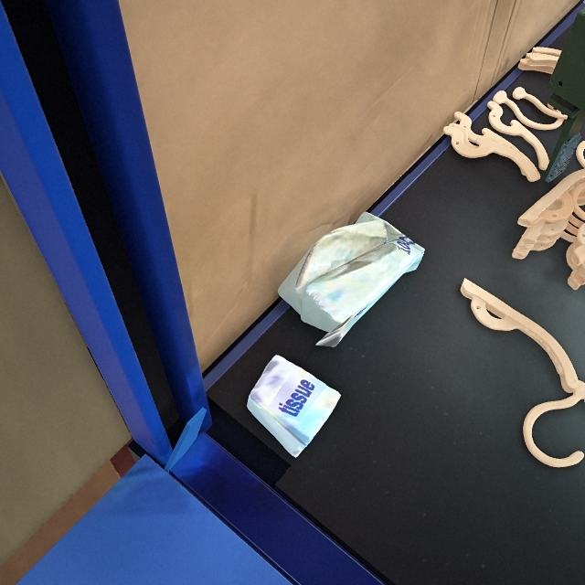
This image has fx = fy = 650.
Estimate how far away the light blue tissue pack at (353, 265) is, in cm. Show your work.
Real span ≈ 11.5 cm
Opposite edges: (300, 318), (394, 227)
Span in the image = √((394 - 300)² + (318 - 227)²) = 131 px
Depth = focal length · real span / span in the image = 650 · 11.5 / 131 = 57.1 cm
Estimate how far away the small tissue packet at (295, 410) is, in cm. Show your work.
Real span ≈ 6.1 cm
Opposite edges: (256, 384), (320, 427)
Span in the image = √((320 - 256)² + (427 - 384)²) = 77 px
Depth = focal length · real span / span in the image = 650 · 6.1 / 77 = 51.5 cm
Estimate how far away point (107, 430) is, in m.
0.478
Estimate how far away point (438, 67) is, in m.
0.621
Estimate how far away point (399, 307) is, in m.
0.578
